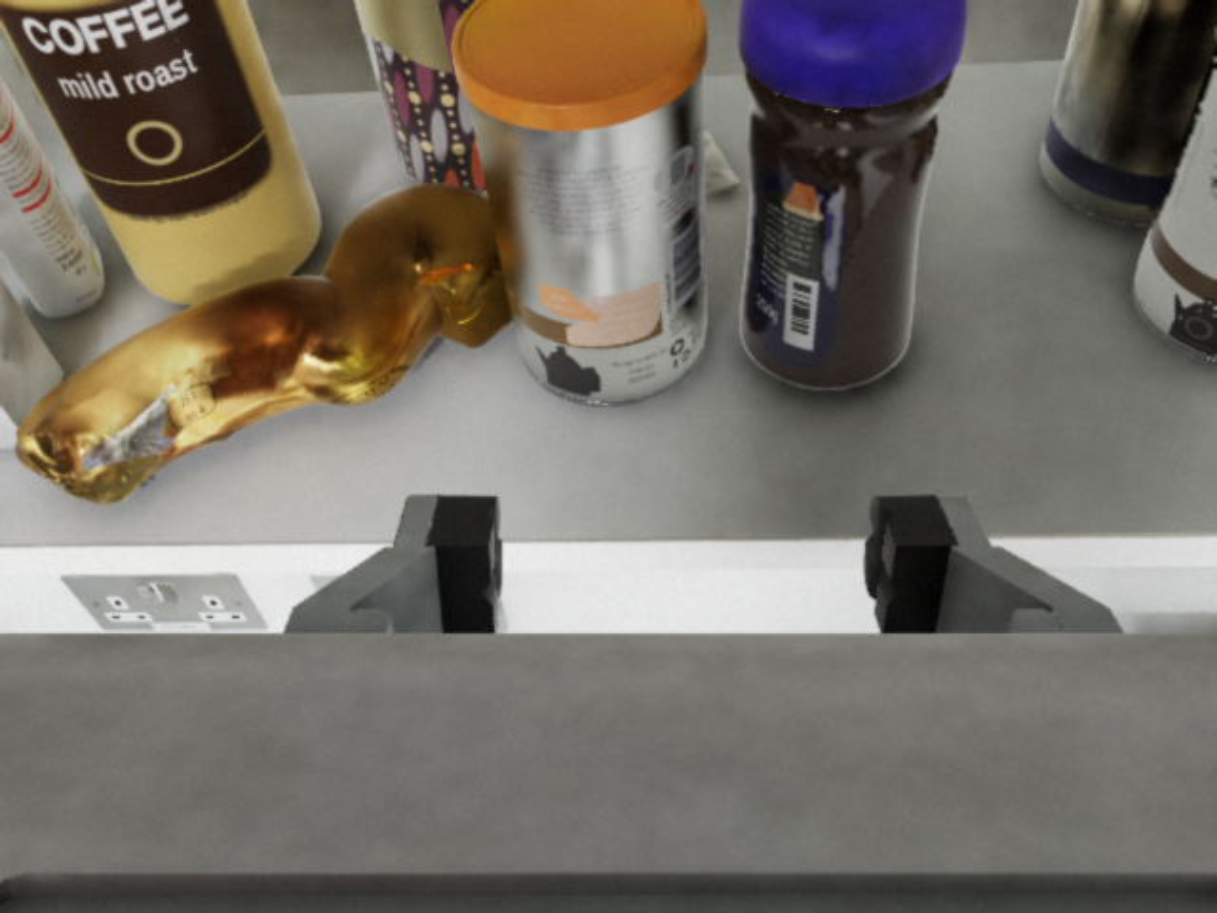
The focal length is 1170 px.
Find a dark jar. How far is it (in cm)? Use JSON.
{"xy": [852, 208], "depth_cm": 35.6}
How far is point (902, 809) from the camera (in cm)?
11.9
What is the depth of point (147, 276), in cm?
47.3
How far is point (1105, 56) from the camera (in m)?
0.42
